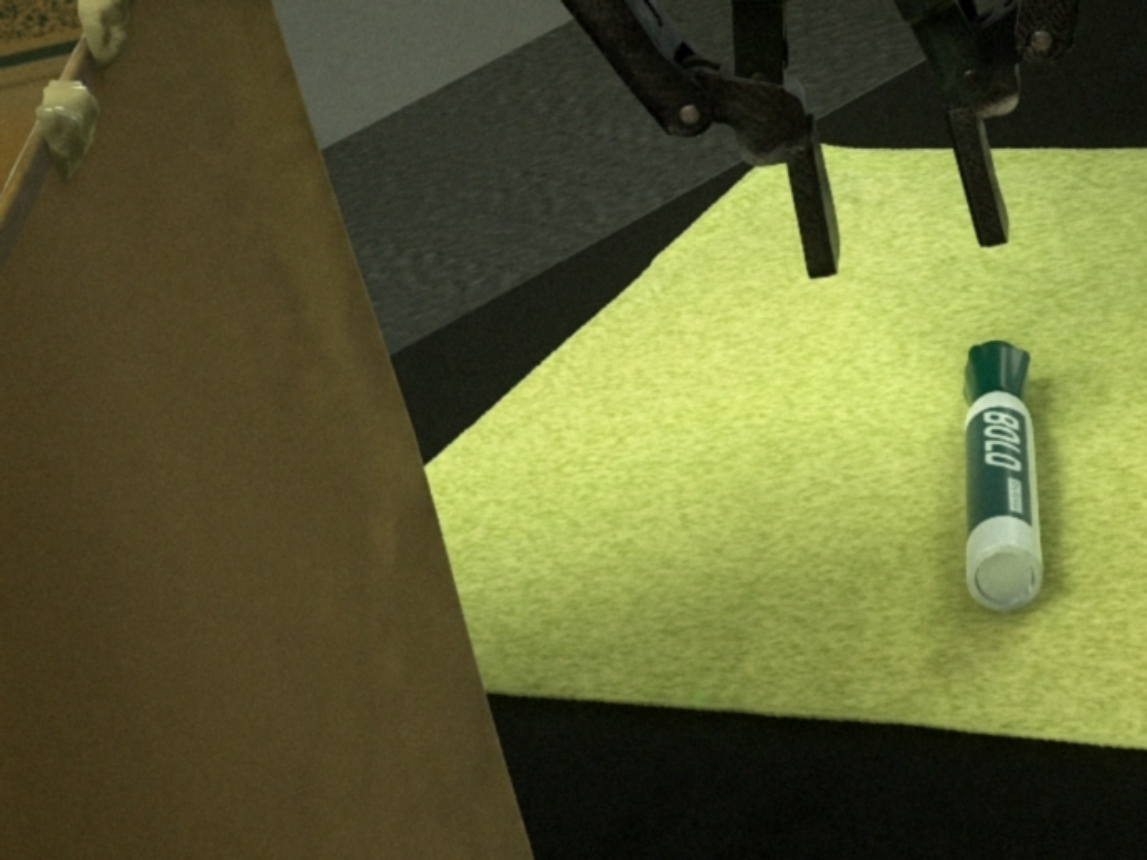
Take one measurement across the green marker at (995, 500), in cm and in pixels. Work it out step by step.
Real span ≈ 1.7 cm
Endpoints: (965, 501), (1036, 500)
Span in the image = √((1036 − 965)² + (501 − 500)²) = 71 px
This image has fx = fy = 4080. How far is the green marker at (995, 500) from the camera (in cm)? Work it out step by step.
Distance from the camera = focal length × real span / span in the image = 4080 × 1.7 / 71 = 97.7 cm
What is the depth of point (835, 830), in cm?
90.6
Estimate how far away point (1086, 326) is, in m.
1.112
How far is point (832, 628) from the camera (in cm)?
98.8
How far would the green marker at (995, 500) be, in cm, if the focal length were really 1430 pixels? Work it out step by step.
Distance from the camera = focal length × real span / span in the image = 1430 × 1.7 / 71 = 34.2 cm
